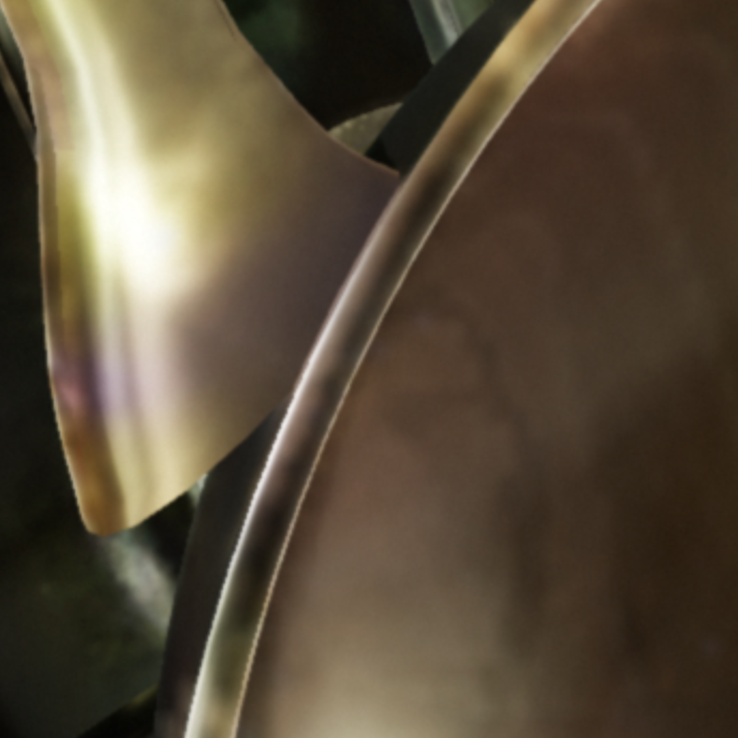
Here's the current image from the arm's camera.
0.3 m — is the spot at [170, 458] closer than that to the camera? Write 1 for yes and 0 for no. 1
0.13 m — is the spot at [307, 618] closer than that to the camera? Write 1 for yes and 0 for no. 0
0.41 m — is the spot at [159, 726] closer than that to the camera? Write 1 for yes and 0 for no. 1
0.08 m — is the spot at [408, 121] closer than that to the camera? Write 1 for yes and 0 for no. 0
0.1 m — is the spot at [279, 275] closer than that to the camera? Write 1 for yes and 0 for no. 0
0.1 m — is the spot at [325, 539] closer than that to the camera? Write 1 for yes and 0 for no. 0
